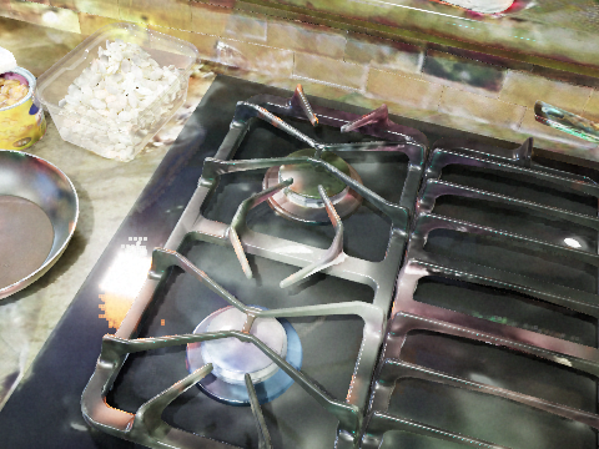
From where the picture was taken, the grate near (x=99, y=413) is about 57 cm away.
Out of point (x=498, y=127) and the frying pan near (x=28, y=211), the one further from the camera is point (x=498, y=127).
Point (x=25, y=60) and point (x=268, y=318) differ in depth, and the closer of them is point (x=268, y=318).
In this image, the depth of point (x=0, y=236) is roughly 73 cm.
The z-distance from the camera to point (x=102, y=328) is 66 cm.
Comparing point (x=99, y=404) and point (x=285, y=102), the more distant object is point (x=285, y=102).
